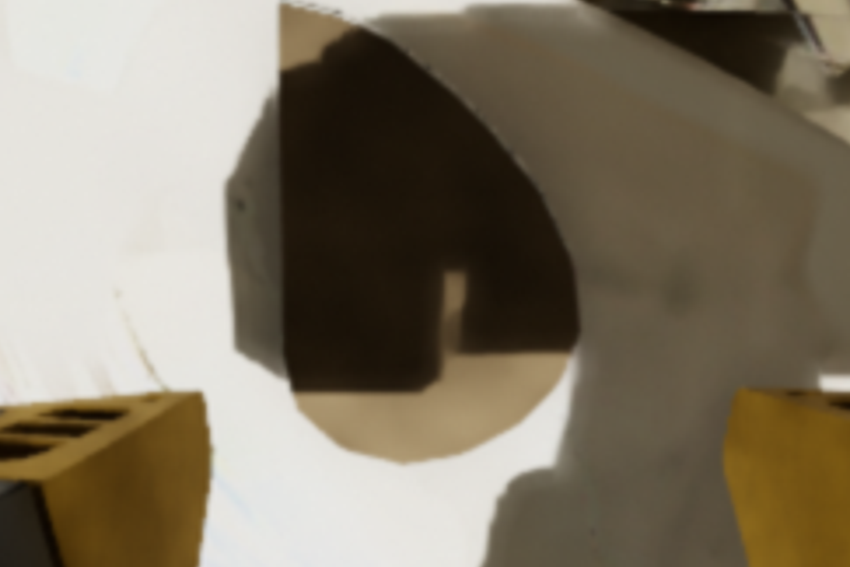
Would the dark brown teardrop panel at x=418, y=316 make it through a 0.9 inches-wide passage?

no

